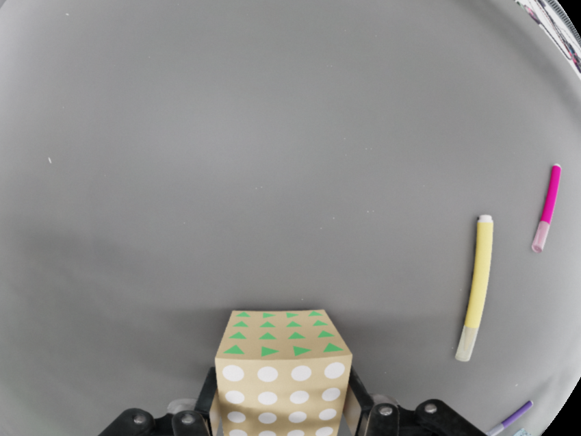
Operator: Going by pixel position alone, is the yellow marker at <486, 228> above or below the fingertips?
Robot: Above
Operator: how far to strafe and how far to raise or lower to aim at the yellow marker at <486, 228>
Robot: Right by 17.2 cm, up by 7.8 cm
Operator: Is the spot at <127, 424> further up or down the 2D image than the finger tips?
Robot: Down
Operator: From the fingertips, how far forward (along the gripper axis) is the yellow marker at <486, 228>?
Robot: 2.9 cm
